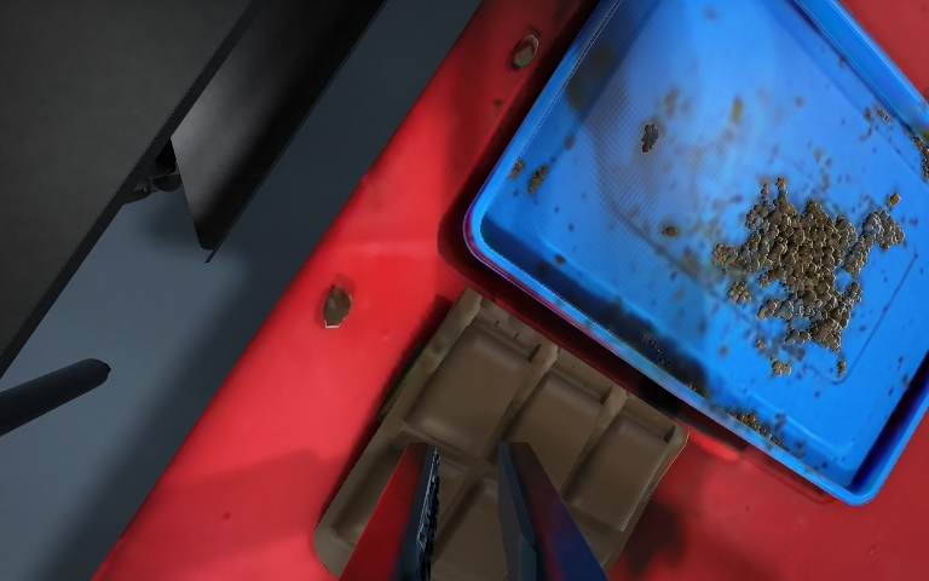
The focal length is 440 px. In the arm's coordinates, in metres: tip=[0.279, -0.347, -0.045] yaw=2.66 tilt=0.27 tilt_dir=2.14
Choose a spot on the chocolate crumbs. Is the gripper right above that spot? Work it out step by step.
Chocolate crumbs: pixel (807, 266)
Spot straight below the gripper: (449, 438)
Error right in the picture: about 0.155 m
Error up in the picture: about 0.057 m
Picture right, in the arm's axes = (cos(yaw), sin(yaw)) = (cos(2.66), sin(2.66)) = (-0.886, 0.463)
Picture up, in the arm's axes = (-sin(yaw), cos(yaw)) = (-0.463, -0.886)
Move = error right * picture right + error up * picture up = 0.155 * (-0.886, 0.463) + 0.057 * (-0.463, -0.886) = (-0.164, 0.021) m
Target = tip + move = (0.279, -0.347) + (-0.164, 0.021) = (0.115, -0.326) m
Length of the move = sqrt((-0.164)^2 + 0.021^2) = 0.165 m
Lined up (within 0.02 m)? 0.165 >= 0.02, so no
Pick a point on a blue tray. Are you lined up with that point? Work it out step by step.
Blue tray: pixel (653, 85)
Spot straight below the gripper: (449, 438)
Error right in the picture: about 0.081 m
Error up in the picture: about 0.126 m
Picture right, in the arm's axes = (cos(yaw), sin(yaw)) = (cos(2.66), sin(2.66)) = (-0.886, 0.463)
Picture up, in the arm's axes = (-sin(yaw), cos(yaw)) = (-0.463, -0.886)
Move = error right * picture right + error up * picture up = 0.081 * (-0.886, 0.463) + 0.126 * (-0.463, -0.886) = (-0.130, -0.074) m
Target = tip + move = (0.279, -0.347) + (-0.130, -0.074) = (0.149, -0.421) m
Length of the move = sqrt((-0.130)^2 + (-0.074)^2) = 0.150 m
Lined up (within 0.02 m)? 0.150 >= 0.02, so no
